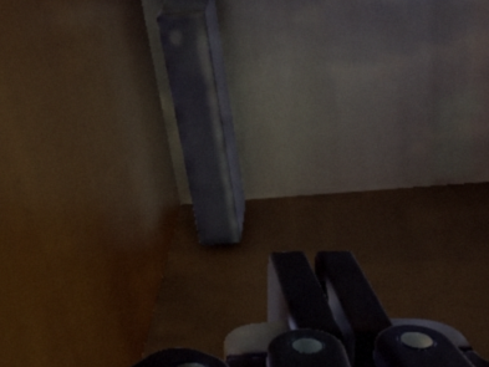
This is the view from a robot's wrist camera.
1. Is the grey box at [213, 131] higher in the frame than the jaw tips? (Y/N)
Y
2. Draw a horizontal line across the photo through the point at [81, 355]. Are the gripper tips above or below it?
above
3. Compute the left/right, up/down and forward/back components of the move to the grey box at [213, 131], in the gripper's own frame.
0.2cm to the left, then 2.4cm down, then 23.8cm forward
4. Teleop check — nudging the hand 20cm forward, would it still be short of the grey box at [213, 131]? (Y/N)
Y
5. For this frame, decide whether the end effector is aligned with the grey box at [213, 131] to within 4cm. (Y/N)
Y
